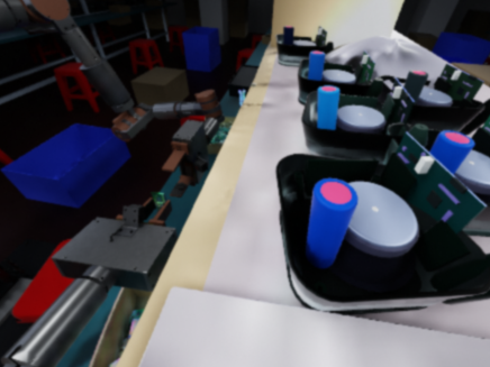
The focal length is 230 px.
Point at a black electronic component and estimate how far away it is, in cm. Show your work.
Pixel: (292, 57)
Edges: (276, 46), (333, 46)
Apparent span = 333 - 276 = 57 px
Real span ≈ 11.9 cm
Distance from the camera = focal length · real span / apparent span = 230 · 11.9 / 57 = 48.0 cm
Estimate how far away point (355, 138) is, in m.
0.223
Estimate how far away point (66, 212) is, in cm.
155.1
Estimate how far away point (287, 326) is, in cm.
12.3
